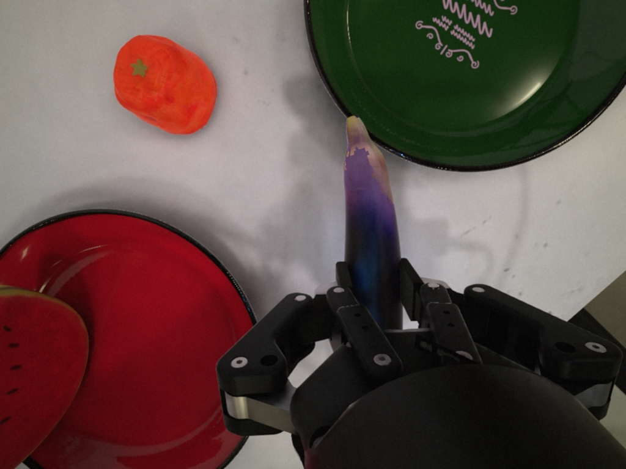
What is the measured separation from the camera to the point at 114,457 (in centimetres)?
30.4

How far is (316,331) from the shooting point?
0.158 metres

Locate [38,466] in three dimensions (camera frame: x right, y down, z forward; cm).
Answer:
(-23.1, 19.6, 28.8)

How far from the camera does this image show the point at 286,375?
0.116 metres

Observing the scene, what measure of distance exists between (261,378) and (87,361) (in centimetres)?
26.5

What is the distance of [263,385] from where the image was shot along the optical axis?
0.367ft

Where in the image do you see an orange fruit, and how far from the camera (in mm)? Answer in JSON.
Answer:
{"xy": [145, 71], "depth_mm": 225}

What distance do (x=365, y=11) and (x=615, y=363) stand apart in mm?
253

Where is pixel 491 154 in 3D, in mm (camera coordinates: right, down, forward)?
(123, -55, 237)

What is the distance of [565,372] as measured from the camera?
11.1 centimetres

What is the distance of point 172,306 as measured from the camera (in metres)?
0.291

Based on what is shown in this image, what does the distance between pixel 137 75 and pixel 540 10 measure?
0.929ft

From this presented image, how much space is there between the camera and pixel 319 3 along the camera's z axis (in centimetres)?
23.1

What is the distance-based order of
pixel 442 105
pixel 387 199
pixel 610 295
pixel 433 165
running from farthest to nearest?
pixel 610 295, pixel 442 105, pixel 433 165, pixel 387 199

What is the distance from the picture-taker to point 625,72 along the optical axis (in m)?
0.221

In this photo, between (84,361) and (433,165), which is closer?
(433,165)

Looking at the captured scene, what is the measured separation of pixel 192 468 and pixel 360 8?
386 mm

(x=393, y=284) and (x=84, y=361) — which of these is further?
(x=84, y=361)
